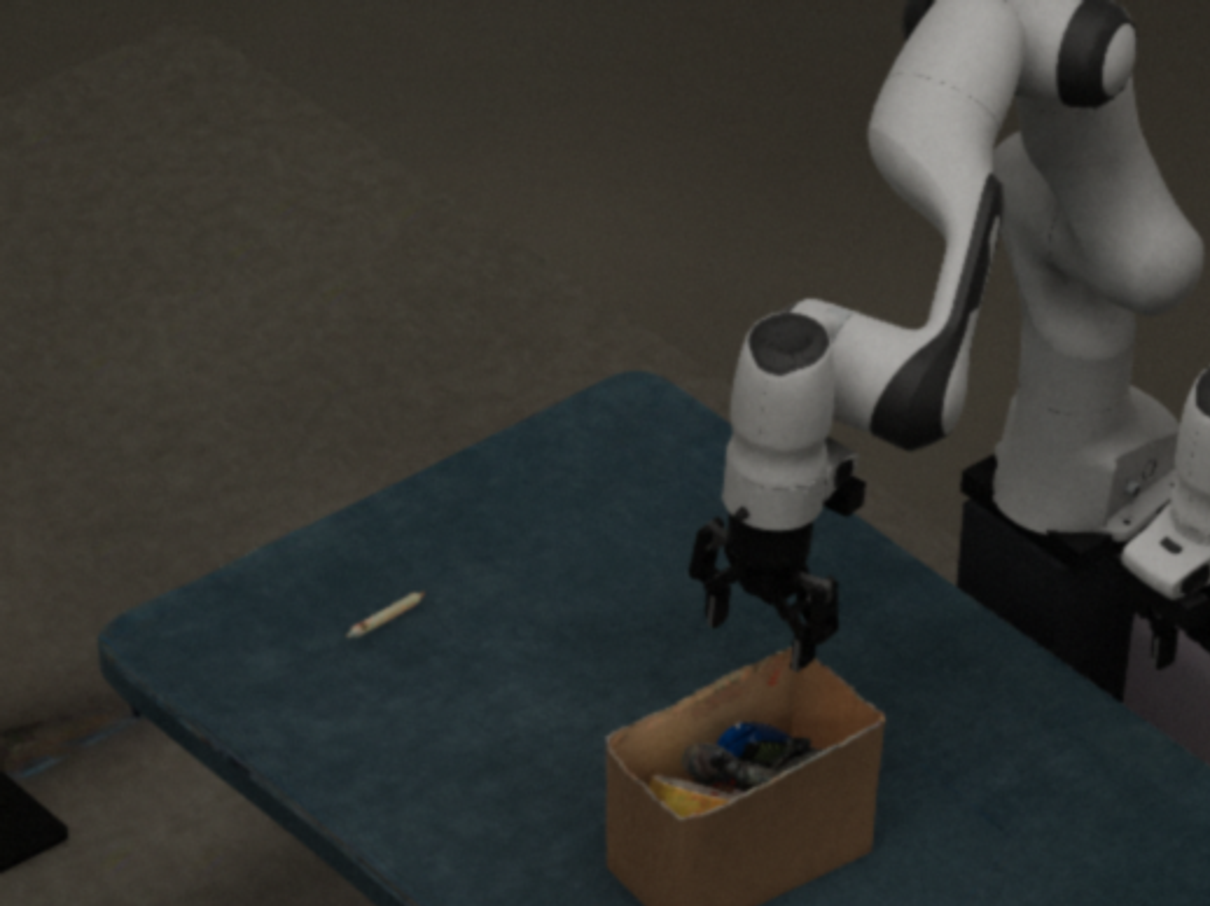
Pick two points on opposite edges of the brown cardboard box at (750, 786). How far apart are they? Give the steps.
Actual span ≈ 28.6 cm
Edge pixels: (607, 858), (885, 719)
Span in the image = √((885 − 607)² + (858 − 719)²) = 311 px
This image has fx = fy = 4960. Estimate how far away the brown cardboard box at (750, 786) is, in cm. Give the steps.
Depth = focal length × actual span / span in the image = 4960 × 28.6 / 311 = 456.1 cm
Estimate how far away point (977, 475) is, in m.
4.998
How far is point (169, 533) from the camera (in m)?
6.119
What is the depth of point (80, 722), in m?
5.837
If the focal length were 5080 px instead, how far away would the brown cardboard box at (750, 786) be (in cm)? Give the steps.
Depth = focal length × actual span / span in the image = 5080 × 28.6 / 311 = 467.2 cm
